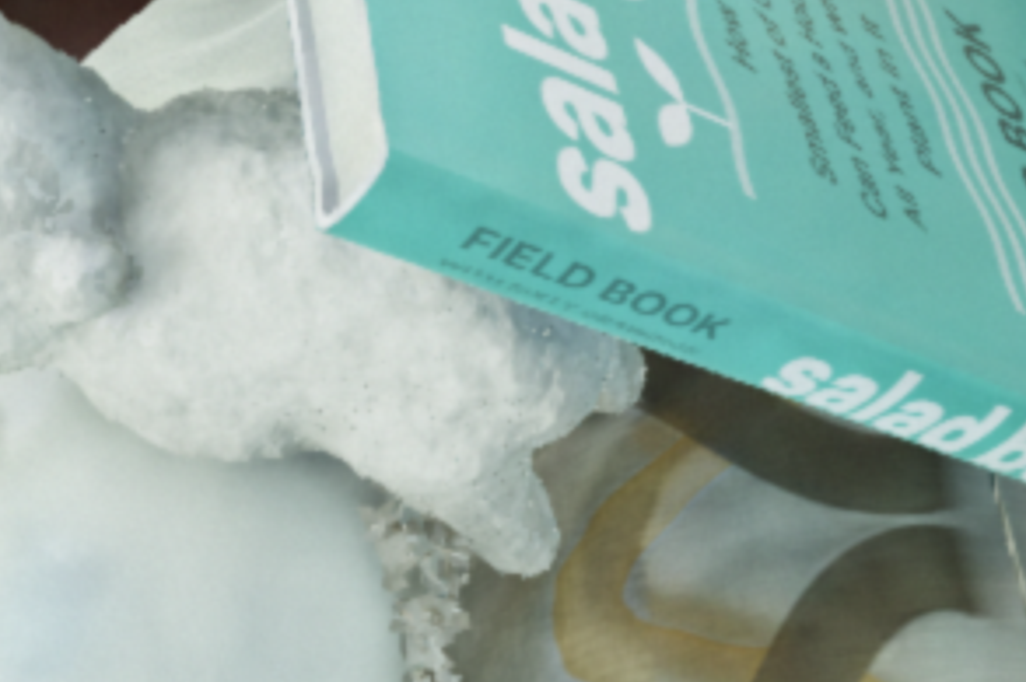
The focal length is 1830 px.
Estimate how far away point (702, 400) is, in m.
0.455
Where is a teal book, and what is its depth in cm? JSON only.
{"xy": [628, 12], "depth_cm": 34.4}
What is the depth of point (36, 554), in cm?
36.8
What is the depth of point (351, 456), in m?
0.367
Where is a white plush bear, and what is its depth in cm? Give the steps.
Pixel: (92, 225)
Edges: (162, 447), (281, 87)
Size in the image = √((281 - 162)² + (447 - 87)²) = 379 px
Actual size ≈ 7.8 cm
Depth = focal length · actual size / size in the image = 1830 · 7.8 / 379 = 37.7 cm
